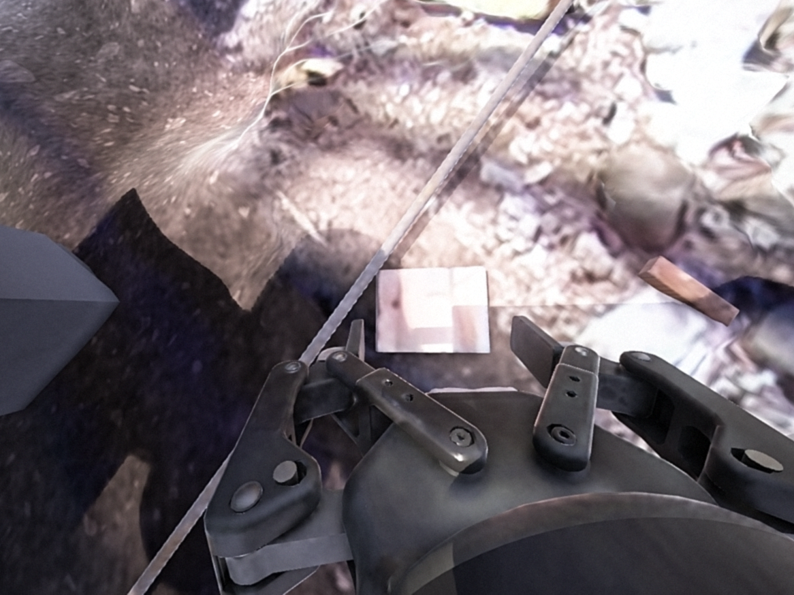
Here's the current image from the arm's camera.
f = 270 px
by how far is the long grey rod near (375, 265) above or below the gripper axis in the wrist cam image
1) down: 3.3 centimeters 2) up: 3.3 centimeters
-> 2
remaining gripper advance to the point at (71, 272)?
1) 7.5 centimeters 2) 3.8 centimeters 3) 28.7 centimeters 4) 14.6 centimeters
-> 1
alignment move for the point at (71, 272)?
1) right: 31.0 centimeters / up: 1.3 centimeters 2) left: 31.0 centimeters / up: 1.3 centimeters
-> 2
